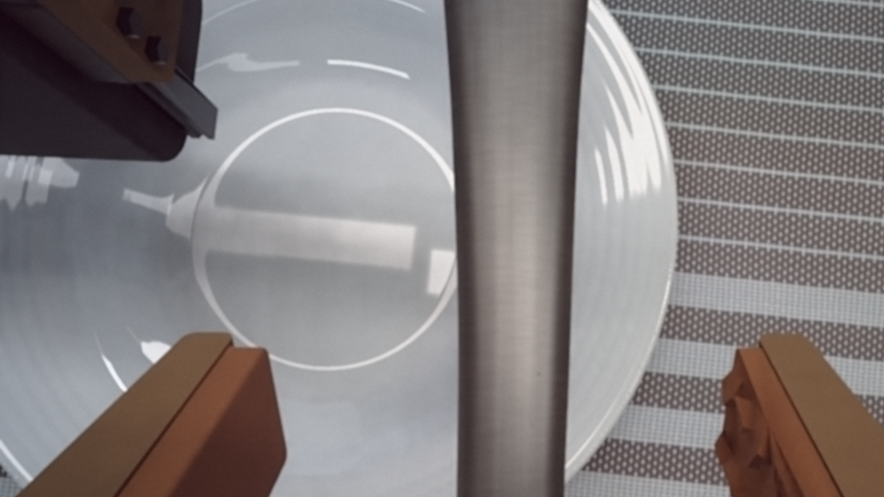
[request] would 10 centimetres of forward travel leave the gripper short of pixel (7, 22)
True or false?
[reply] False.
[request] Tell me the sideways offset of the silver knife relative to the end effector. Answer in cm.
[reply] 0.2 centimetres to the right.
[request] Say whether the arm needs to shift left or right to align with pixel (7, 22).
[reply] Left.
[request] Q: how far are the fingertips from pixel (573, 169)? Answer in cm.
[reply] 3.2 centimetres.
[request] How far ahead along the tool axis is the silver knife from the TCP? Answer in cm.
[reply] 1.6 centimetres.
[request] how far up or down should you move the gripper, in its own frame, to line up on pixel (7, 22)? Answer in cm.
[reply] 2.6 centimetres up.
